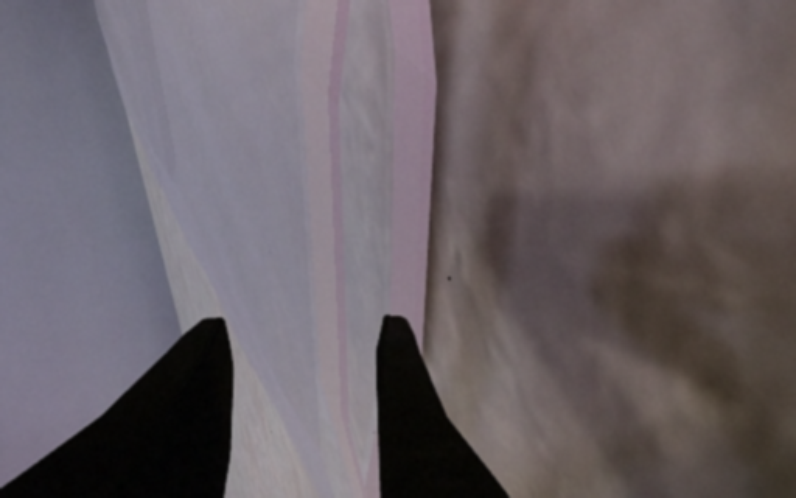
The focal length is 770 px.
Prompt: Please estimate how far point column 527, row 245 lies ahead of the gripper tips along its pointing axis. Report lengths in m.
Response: 0.008

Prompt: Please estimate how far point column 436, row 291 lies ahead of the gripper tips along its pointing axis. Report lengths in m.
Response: 0.032

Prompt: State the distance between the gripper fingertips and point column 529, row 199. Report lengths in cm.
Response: 4.7

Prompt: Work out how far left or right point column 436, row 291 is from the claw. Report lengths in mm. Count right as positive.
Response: 25

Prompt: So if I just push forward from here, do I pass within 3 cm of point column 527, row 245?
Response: No.

